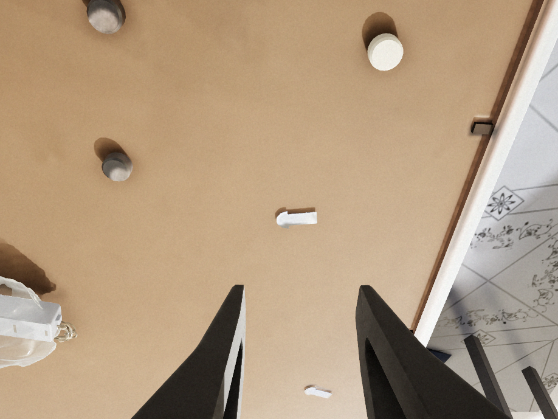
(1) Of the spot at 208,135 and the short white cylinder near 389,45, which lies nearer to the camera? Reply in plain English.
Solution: Looking at the spot at 208,135 and the short white cylinder near 389,45, what sits nearer the lens is the short white cylinder near 389,45.
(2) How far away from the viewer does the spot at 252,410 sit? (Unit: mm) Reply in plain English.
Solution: The distance between the lens and the spot at 252,410 is 307 mm.
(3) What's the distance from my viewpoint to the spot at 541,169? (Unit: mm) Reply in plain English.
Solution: The camera sees the spot at 541,169 at a depth of 1218 mm.
